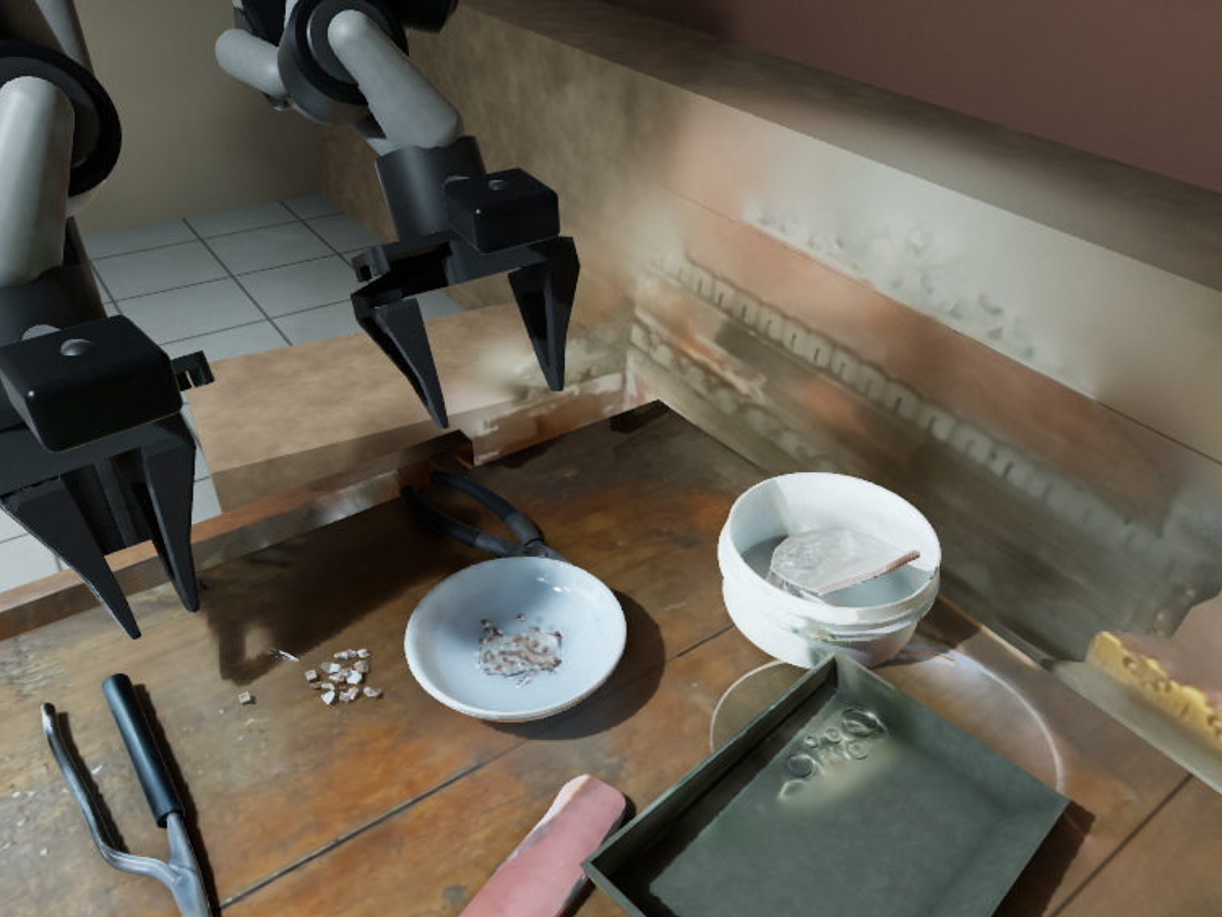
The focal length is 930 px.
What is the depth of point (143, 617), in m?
0.460
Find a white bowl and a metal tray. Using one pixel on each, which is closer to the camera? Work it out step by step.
White bowl: at (580, 612), depth ≈ 45.4 cm
Metal tray: at (818, 815), depth ≈ 38.3 cm
Comparison: 38.3 < 45.4
Closer to the camera: metal tray
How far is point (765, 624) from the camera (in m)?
0.445
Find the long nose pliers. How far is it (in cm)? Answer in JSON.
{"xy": [195, 916], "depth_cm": 33.5}
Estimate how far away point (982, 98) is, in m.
1.636
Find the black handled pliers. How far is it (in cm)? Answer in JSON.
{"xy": [435, 516], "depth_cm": 51.9}
